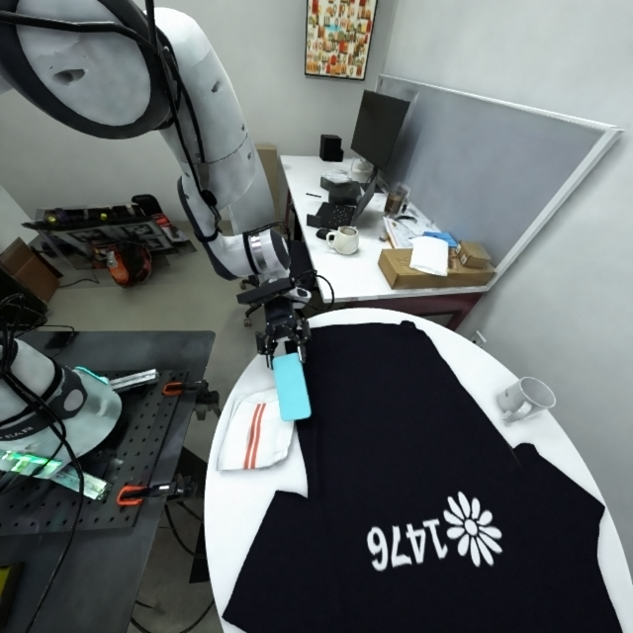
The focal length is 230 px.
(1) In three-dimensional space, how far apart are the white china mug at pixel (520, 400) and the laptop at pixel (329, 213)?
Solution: 120.2cm
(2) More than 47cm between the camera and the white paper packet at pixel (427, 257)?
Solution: yes
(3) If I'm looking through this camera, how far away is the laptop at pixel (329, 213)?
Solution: 135.7cm
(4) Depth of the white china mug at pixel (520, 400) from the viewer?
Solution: 59.3cm
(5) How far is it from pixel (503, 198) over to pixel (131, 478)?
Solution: 143.8cm
